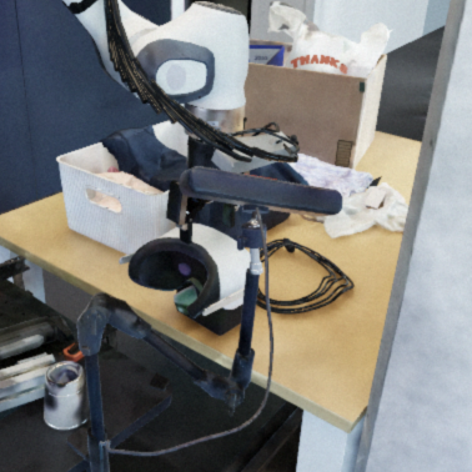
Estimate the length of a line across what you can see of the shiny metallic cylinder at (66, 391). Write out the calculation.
Physical size: about 8.9 cm
Edge pixels: (66, 360), (66, 429)
Size in pixels = 429 - 360 = 69 px
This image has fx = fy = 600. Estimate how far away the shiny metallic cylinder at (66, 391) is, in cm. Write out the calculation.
Distance from the camera = focal length * physical size / size in pixels = 600 * 8.9 / 69 = 77.4 cm
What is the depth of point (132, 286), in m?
1.118
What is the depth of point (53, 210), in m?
1.380
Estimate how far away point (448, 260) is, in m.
0.679
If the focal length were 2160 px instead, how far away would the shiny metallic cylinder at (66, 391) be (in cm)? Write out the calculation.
Distance from the camera = focal length * physical size / size in pixels = 2160 * 8.9 / 69 = 278.6 cm
